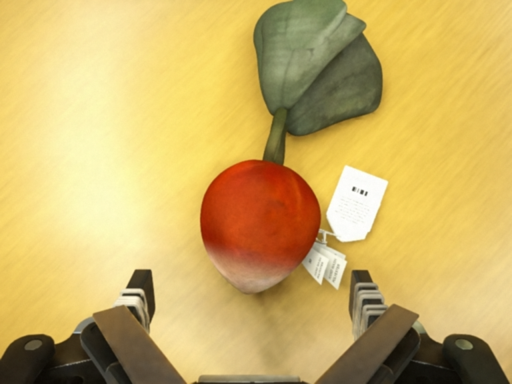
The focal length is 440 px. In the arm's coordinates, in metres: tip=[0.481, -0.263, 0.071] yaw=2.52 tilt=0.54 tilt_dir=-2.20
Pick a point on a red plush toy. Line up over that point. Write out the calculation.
Red plush toy: at (261, 208)
Where the gripper would land: (252, 273)
Gap right in the picture: about 0.005 m
Gap up in the picture: about 0.034 m
Picture right, in the arm's axes = (cos(yaw), sin(yaw)) = (cos(2.52), sin(2.52)) = (-0.813, 0.582)
Picture up, in the arm's axes = (-sin(yaw), cos(yaw)) = (-0.582, -0.813)
Move = gap right * picture right + gap up * picture up = 0.005 * (-0.813, 0.582) + 0.034 * (-0.582, -0.813) = (-0.024, -0.025) m
Target = tip + move = (0.481, -0.263) + (-0.024, -0.025) = (0.457, -0.288) m
Distance to move = sqrt((-0.024)^2 + (-0.025)^2) = 0.035 m
Lined up already (within 0.02 m)? 0.035 >= 0.02, so no
